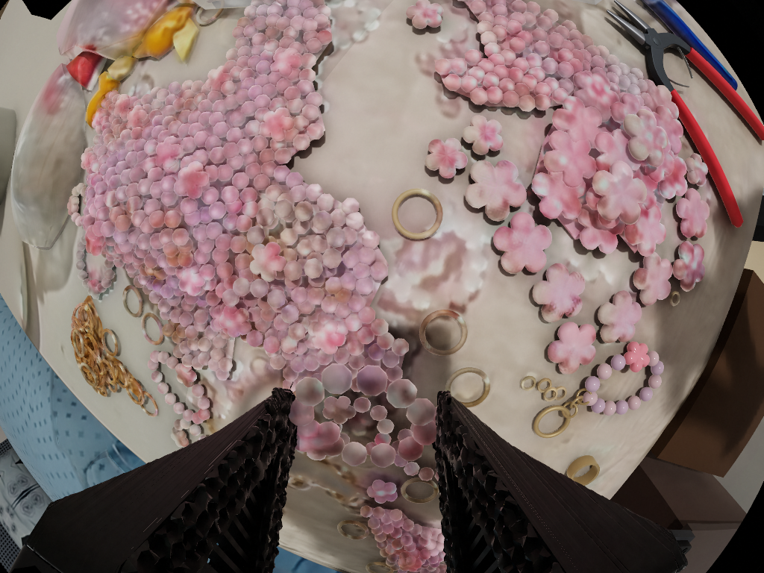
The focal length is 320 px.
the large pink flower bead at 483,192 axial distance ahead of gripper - 2.5 in
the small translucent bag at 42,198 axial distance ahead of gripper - 3.5 in
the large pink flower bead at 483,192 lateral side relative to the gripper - right
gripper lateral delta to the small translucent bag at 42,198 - left by 10.3 in
